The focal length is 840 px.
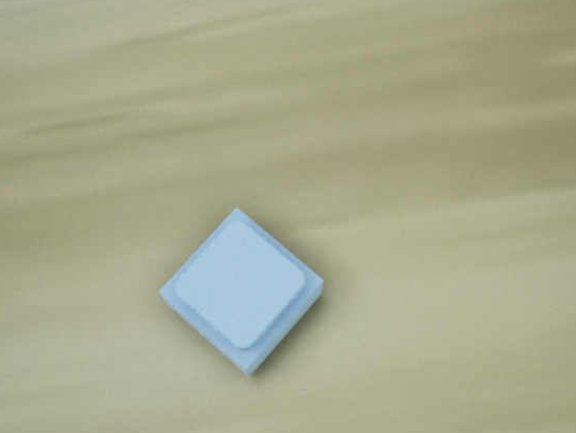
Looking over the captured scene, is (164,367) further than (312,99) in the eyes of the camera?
No

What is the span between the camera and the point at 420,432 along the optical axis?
233mm

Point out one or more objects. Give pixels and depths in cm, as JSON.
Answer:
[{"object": "light blue square brick", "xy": [260, 309], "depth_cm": 21.8}]

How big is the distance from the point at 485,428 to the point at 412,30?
124mm

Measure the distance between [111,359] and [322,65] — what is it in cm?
11.1

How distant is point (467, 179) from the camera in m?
0.25

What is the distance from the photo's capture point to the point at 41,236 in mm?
249

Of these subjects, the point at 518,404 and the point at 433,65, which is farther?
the point at 433,65

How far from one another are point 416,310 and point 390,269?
14 millimetres

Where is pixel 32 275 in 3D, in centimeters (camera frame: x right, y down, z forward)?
(-7.5, 1.7, 24.5)

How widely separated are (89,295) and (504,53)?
0.486ft

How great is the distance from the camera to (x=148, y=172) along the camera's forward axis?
0.25m

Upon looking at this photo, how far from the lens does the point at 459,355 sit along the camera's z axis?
23.9 centimetres

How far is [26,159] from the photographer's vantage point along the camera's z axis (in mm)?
256

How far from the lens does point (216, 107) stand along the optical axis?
0.26 meters

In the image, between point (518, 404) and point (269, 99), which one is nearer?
point (518, 404)

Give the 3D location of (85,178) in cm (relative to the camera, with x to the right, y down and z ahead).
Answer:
(-6.2, -1.1, 25.4)

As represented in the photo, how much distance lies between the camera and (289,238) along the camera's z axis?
24.8cm
